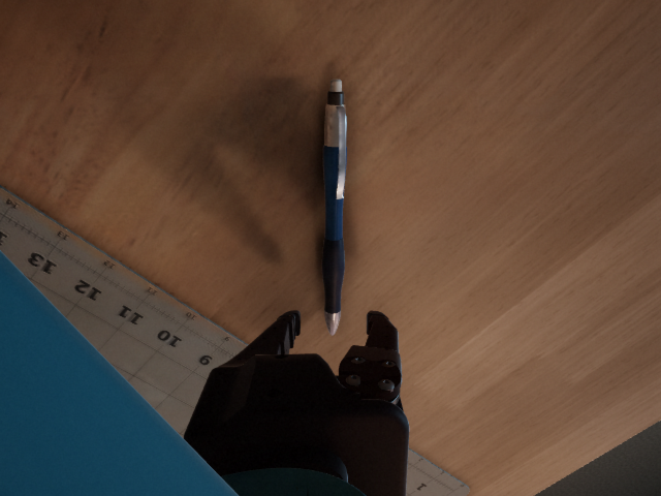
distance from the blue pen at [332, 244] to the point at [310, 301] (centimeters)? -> 4.5 cm
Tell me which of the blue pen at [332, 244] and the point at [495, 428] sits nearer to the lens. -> the blue pen at [332, 244]
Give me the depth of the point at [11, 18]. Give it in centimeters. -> 16.9 cm
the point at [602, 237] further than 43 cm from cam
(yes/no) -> no
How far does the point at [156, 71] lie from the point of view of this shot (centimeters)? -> 18.2 cm
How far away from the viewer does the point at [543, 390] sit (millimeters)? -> 293 mm
